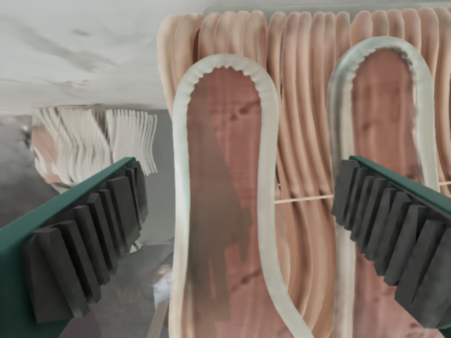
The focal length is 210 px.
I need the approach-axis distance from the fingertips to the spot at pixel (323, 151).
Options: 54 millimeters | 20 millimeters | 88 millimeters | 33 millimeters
54 millimeters
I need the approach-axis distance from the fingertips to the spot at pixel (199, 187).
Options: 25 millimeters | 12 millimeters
25 millimeters
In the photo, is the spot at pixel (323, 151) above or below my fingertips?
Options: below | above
above
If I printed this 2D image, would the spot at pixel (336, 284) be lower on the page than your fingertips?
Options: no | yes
yes
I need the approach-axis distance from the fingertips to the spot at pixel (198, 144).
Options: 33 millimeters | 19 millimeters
33 millimeters
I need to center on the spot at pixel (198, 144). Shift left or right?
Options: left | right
left
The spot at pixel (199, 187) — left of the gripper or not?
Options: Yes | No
Yes
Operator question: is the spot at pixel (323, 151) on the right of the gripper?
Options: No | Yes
Yes
